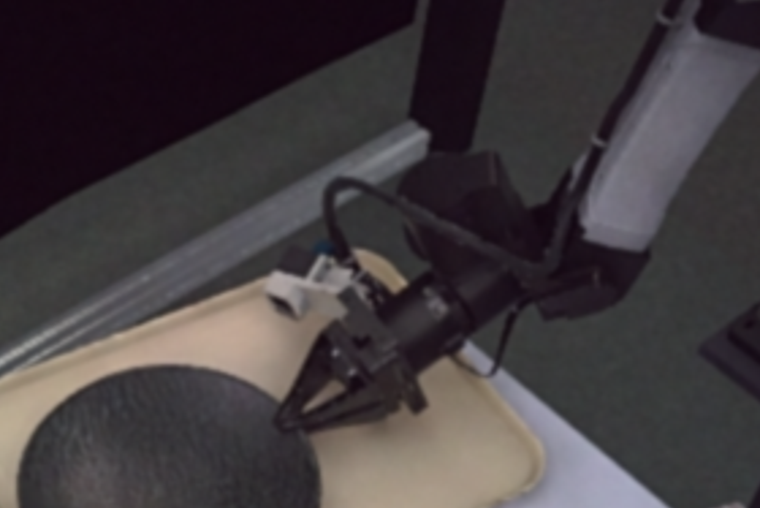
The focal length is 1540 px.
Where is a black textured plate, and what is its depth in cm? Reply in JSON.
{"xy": [139, 503], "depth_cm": 106.6}
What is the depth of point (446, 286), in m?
1.069
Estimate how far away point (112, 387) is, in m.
1.109
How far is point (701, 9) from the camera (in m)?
0.882
